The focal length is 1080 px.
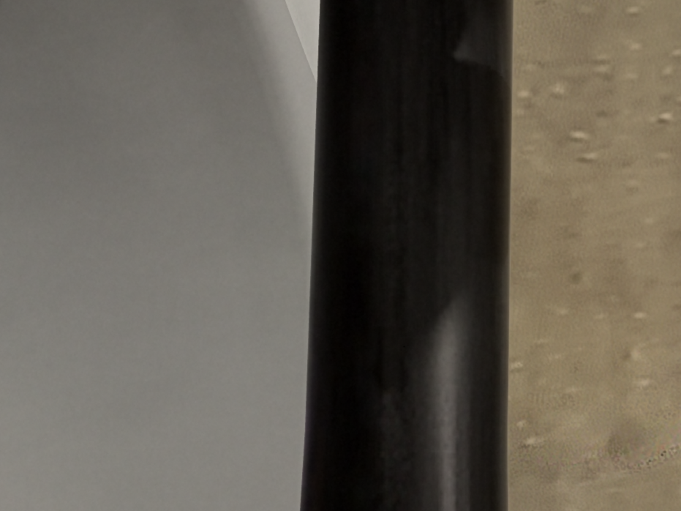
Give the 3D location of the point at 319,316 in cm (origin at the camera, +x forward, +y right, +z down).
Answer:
(16.3, -0.3, 0.9)

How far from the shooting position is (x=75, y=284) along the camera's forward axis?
458 millimetres

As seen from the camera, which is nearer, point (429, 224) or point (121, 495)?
point (429, 224)

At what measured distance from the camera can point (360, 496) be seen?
152mm

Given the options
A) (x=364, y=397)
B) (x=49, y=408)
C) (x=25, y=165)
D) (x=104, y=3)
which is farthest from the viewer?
(x=49, y=408)

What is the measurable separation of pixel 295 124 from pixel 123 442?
15.8cm

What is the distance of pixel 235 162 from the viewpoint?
44.1 centimetres

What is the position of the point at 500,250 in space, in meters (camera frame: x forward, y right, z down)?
(0.163, 0.024, -0.001)

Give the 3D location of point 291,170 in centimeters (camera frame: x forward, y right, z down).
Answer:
(44.2, -2.0, -3.4)

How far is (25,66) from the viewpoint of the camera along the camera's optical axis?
405 millimetres

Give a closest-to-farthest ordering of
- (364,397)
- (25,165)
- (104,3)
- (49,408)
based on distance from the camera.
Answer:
(364,397) → (104,3) → (25,165) → (49,408)

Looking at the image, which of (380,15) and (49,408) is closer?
(380,15)

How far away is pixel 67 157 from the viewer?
43.2 cm

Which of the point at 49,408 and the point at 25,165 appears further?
the point at 49,408

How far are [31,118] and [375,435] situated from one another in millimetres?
304

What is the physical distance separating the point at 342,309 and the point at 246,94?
0.277m

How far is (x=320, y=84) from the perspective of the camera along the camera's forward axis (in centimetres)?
17.2

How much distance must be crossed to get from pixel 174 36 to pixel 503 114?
26.1 cm

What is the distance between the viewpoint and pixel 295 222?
45.2cm

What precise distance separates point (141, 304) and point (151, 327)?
0.011 m

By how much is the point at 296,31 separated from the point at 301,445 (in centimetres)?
17.8

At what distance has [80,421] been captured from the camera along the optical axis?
47.0 centimetres

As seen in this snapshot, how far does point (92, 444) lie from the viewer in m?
0.471
